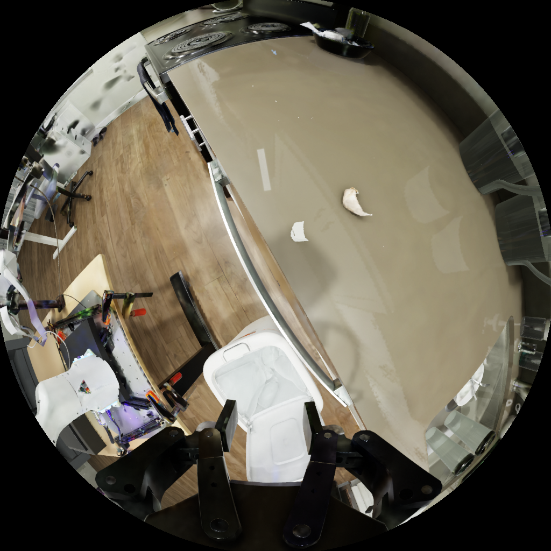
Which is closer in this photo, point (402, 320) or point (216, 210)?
point (402, 320)

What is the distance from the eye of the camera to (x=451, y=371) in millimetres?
204

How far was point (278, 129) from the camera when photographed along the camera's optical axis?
0.22m

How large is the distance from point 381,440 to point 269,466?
21.93 inches

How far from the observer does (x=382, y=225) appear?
215 millimetres

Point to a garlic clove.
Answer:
(355, 206)

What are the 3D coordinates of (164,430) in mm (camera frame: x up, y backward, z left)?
(-84, -68, 60)

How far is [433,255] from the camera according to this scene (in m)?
0.21

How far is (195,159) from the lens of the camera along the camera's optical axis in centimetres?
117.1

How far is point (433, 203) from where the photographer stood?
218mm

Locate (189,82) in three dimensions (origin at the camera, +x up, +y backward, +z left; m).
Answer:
(0.420, -0.233, 0.187)

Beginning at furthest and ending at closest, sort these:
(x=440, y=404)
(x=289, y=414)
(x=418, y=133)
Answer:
(x=289, y=414) → (x=418, y=133) → (x=440, y=404)

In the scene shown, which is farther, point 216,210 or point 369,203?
point 216,210

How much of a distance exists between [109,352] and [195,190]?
3.677 feet

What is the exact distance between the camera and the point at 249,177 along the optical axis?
0.22m

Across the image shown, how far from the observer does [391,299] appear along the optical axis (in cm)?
21.1

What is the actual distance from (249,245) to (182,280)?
45.0 centimetres

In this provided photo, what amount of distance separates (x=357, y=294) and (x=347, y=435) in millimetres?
1566
